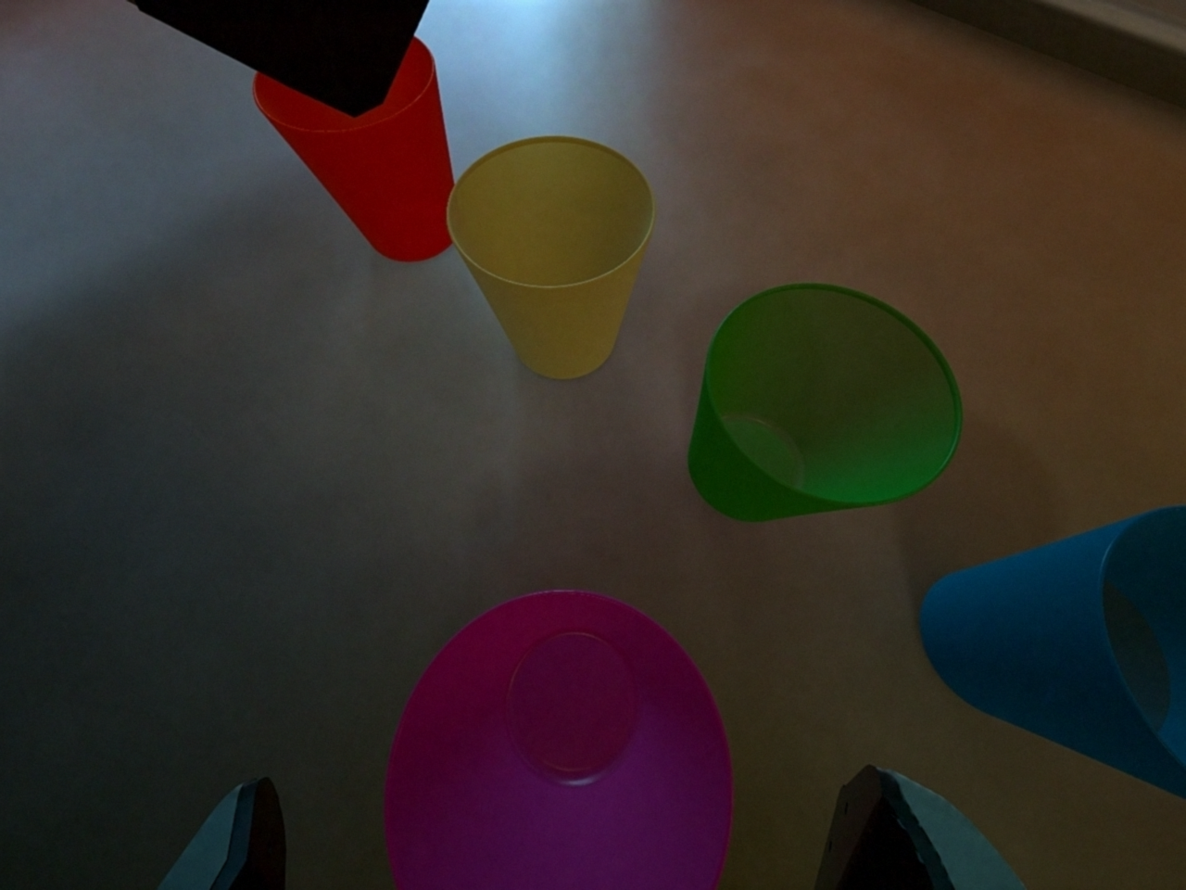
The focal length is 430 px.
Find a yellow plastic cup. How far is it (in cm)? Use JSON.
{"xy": [537, 206], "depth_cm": 20.0}
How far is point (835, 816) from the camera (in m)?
0.085
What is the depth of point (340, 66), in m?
0.060
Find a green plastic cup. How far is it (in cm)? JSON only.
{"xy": [768, 406], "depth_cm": 21.0}
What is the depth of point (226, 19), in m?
0.052
